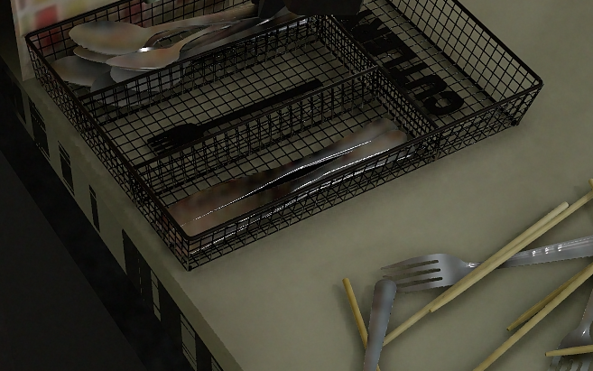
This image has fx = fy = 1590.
Question: How much distance separates the camera from the silver fork at x=449, y=264, in m?
Answer: I'd say 1.151 metres.

Question: How far off is the bamboo chopstick at x=560, y=217 from whoever took this picture, in m?
Answer: Maybe 1.187 metres.

Question: Distance of the silver spoon at x=93, y=40 from camera < 2 metres?
Answer: yep

